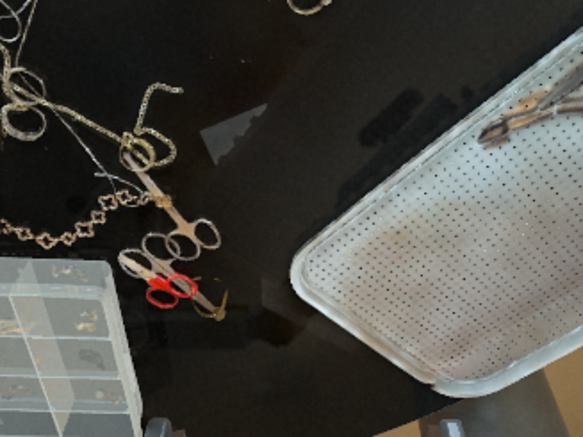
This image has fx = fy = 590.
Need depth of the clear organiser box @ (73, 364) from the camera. 18.3in
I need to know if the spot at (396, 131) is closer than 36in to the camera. Yes
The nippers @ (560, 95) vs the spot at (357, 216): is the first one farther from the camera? No
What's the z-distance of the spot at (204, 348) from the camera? 19.7in
